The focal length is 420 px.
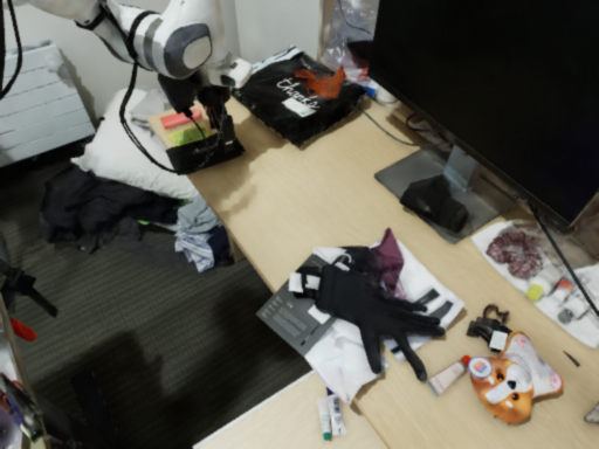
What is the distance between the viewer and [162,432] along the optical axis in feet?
4.347

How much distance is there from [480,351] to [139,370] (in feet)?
3.853

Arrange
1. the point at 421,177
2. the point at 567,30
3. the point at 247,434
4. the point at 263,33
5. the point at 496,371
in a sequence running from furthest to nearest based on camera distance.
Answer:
the point at 263,33 → the point at 421,177 → the point at 247,434 → the point at 496,371 → the point at 567,30

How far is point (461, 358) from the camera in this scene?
0.692m

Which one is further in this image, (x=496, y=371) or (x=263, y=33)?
(x=263, y=33)

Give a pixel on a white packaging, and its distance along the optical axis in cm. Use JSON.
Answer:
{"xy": [414, 276], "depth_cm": 78.7}

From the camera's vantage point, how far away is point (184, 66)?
72.2 cm

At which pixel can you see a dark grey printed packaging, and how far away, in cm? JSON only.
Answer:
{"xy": [294, 331], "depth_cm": 72.8}

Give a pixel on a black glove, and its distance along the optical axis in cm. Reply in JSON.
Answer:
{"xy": [338, 301], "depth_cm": 72.2}

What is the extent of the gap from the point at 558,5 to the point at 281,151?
630 millimetres

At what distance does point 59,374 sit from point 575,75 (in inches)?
65.11

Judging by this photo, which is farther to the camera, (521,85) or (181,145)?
(181,145)

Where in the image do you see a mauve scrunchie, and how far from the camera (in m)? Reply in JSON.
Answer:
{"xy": [493, 251], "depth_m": 0.822}

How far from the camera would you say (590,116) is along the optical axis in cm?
57.5

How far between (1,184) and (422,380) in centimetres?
217.5

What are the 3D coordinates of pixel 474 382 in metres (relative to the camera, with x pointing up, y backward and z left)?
(-0.245, -0.644, -0.271)

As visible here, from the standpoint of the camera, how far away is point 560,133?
24.43 inches

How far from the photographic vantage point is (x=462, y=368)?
67.6 cm

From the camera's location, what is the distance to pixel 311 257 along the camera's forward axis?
31.58 inches

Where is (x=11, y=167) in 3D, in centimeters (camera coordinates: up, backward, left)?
(27.5, -202.1, 140.0)

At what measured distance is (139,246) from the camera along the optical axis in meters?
1.781

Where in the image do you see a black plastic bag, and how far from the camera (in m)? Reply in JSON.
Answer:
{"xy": [274, 99], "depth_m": 1.141}
